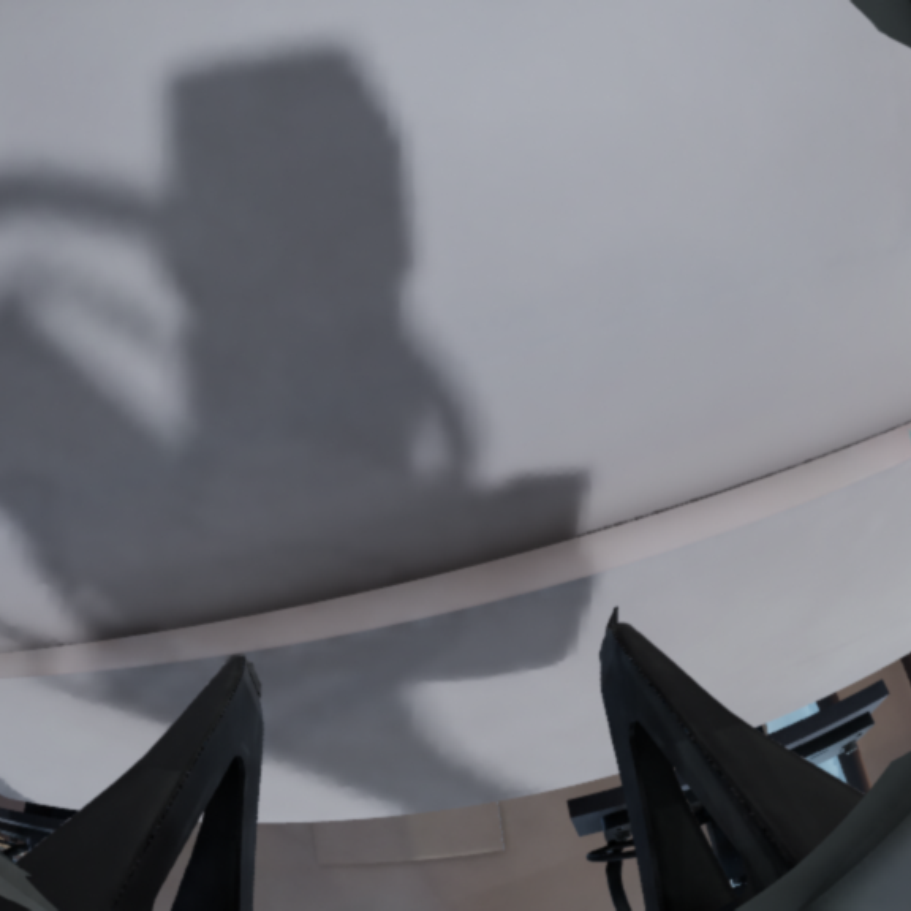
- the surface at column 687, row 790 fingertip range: 287 millimeters
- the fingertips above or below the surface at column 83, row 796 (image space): above
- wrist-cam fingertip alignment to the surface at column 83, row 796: 223 millimeters to the left; 241 millimeters down
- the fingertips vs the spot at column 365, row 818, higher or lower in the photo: higher
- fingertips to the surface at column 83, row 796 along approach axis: 51 millimeters
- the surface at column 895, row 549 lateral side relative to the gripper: right
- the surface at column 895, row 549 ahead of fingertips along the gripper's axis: 30 millimeters
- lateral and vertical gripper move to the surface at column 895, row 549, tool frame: 166 millimeters to the right; 12 millimeters down
